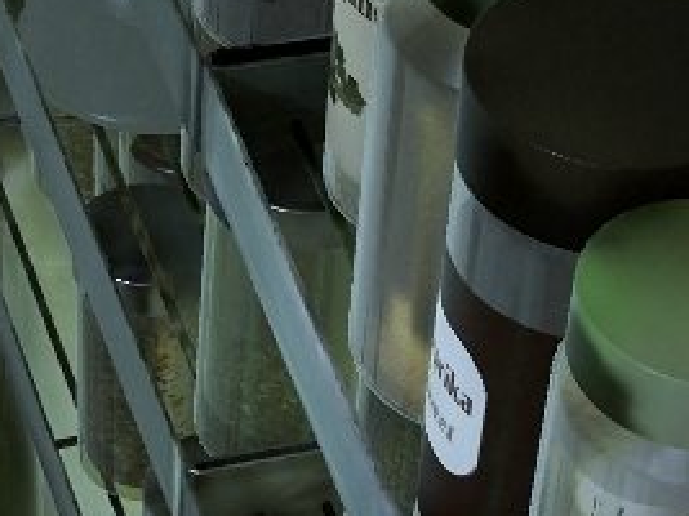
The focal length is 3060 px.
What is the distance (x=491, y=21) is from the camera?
19.58 inches

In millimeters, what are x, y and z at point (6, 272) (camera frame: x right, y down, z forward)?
(-148, 6, 1343)

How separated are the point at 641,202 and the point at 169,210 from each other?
1.340ft

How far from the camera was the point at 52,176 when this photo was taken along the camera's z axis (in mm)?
826

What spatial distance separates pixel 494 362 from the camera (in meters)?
0.51

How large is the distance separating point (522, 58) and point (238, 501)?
0.27 m

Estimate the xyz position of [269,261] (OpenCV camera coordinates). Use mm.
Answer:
(-15, 1, 615)

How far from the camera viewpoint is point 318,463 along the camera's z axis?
0.74 meters

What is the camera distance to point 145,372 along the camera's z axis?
75.4 centimetres

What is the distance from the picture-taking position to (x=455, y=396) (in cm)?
52.4

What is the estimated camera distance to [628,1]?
504mm

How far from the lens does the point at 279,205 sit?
0.69 meters

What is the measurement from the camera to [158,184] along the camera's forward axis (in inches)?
34.77

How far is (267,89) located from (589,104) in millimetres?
177

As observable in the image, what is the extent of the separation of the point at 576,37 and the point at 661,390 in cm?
7.2

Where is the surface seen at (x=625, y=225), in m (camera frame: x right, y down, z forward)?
(0.043, -0.005, 0.472)
